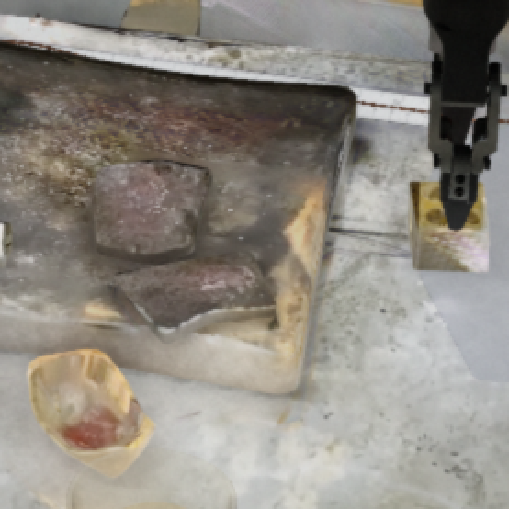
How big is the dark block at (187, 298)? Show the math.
Real size ~ 7.4 cm
Opposite edges: (134, 309), (266, 283)
Apparent size = sqrt((266 - 134)**2 + (309 - 283)**2) = 135 px
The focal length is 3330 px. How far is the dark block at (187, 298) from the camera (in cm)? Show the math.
Distance = focal length * real size / apparent size = 3330 * 7.4 / 135 = 182.5 cm
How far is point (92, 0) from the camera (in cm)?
234.1
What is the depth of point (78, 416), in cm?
179.8
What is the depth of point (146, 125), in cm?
193.6
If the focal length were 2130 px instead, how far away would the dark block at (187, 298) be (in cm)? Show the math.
Distance = focal length * real size / apparent size = 2130 * 7.4 / 135 = 116.8 cm
